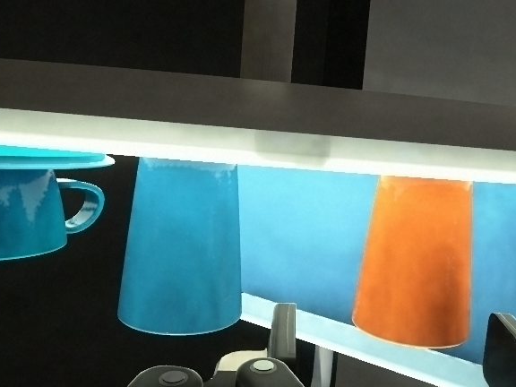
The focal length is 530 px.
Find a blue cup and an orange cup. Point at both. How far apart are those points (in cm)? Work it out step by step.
Blue cup: at (166, 240), depth ≈ 15.7 cm
Orange cup: at (413, 239), depth ≈ 16.4 cm
Difference across the image ≈ 7.5 cm
Depth difference = 16.4 - 15.7 = 0.7 cm
Distance = √(difference across the image² + depth difference²) = √(7.5² + 0.7²) = 7.5 cm
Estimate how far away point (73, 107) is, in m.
0.132
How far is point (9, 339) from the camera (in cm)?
113.8
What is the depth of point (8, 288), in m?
1.123
